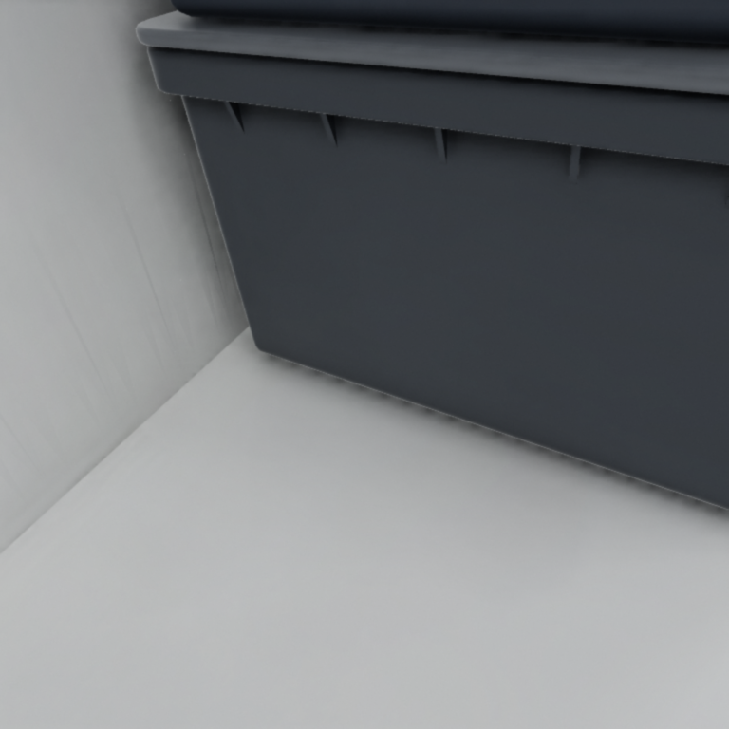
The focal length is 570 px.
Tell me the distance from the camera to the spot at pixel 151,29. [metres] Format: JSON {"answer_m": 0.164}
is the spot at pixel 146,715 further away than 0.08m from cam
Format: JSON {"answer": true}
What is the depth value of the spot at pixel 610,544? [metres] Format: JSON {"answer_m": 0.180}
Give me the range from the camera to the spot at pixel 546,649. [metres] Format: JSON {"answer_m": 0.158}
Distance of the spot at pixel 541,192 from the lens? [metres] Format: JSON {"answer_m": 0.145}
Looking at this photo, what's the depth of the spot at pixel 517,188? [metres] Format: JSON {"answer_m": 0.147}
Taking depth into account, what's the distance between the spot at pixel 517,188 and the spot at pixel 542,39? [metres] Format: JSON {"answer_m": 0.033}
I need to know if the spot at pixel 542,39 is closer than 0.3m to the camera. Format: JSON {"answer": true}
